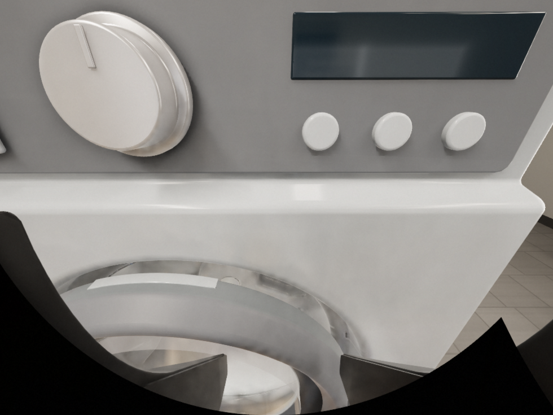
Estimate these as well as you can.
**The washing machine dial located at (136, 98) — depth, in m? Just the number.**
0.071

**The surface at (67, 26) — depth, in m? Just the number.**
0.062

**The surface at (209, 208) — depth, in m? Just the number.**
0.096

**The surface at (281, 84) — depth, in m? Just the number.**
0.086

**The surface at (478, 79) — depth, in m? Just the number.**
0.087

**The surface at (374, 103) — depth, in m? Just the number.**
0.090

